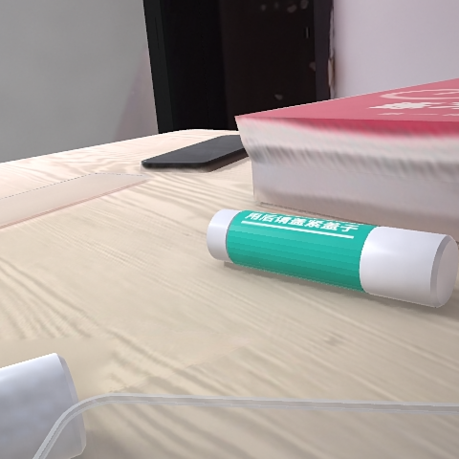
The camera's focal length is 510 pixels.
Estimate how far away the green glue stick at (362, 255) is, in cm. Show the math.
Physical size ≈ 7.1 cm
Edges: (260, 235), (456, 274)
Apparent size = √((456 − 260)² + (274 − 235)²) = 200 px
Distance = focal length × physical size / apparent size = 510 × 7.1 / 200 = 18.1 cm
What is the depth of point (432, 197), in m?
0.231
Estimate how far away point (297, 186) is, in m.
0.300
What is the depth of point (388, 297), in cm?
18.3
